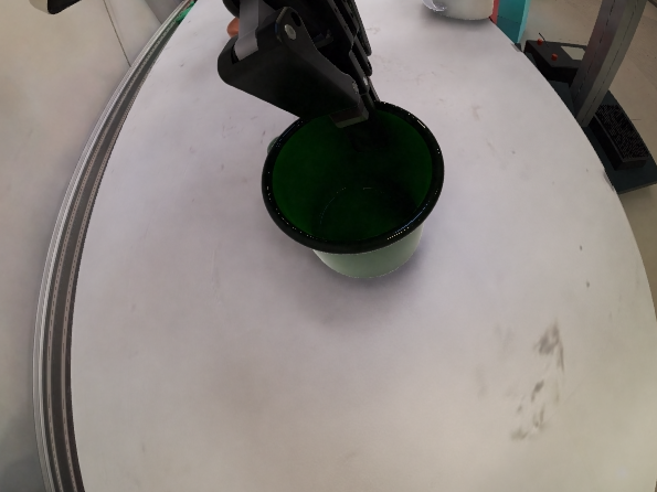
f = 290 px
Prompt: From the camera's point of view, is the surface at [499, 423] or the surface at [520, 135] farther away?
[1] the surface at [499, 423] [2] the surface at [520, 135]
Response: 2

Prompt: please estimate depth for the surface at [519, 487]
[1] 11.6 cm [2] 44.1 cm [3] 28.2 cm [4] 18.1 cm
Response: 1

Prompt: In this image, is the green mug located at [388, 189] over 40 cm away from the camera?
[1] No [2] Yes
Response: 1

Prompt: At what distance from the camera does the surface at [527, 138] appear?
[1] 6.1 cm [2] 11.1 cm [3] 20.1 cm [4] 36.6 cm
Response: 3

Prompt: Let me know the depth of the surface at [517, 348].
[1] 25.3 cm [2] 15.4 cm
Response: 2

Prompt: What's nearer the camera in this picture, the surface at [314, 20] or the surface at [417, 482]?
[1] the surface at [417, 482] [2] the surface at [314, 20]
Response: 2

